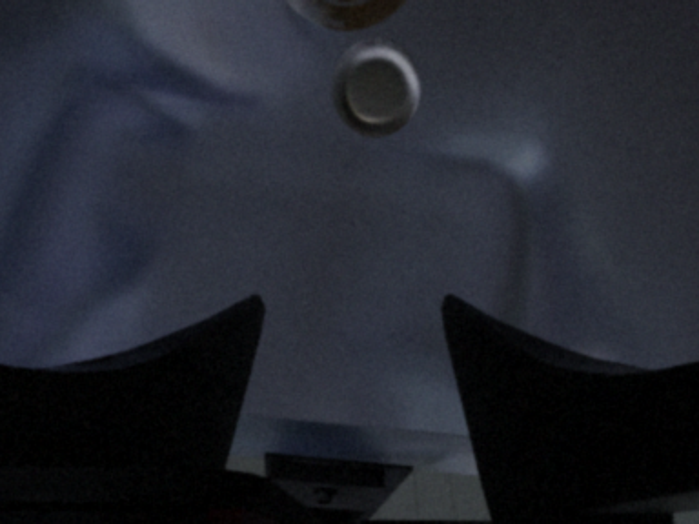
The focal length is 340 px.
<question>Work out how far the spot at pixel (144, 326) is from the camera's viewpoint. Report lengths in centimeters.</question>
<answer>20.2</answer>
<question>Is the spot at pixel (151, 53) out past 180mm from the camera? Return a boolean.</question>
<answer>True</answer>
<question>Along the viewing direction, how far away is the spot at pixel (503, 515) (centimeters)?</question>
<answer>9.4</answer>
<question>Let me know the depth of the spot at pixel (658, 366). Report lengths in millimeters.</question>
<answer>155</answer>
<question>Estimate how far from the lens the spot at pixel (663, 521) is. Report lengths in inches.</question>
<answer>2.5</answer>
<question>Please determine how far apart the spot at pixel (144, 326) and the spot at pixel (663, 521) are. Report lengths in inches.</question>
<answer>8.9</answer>
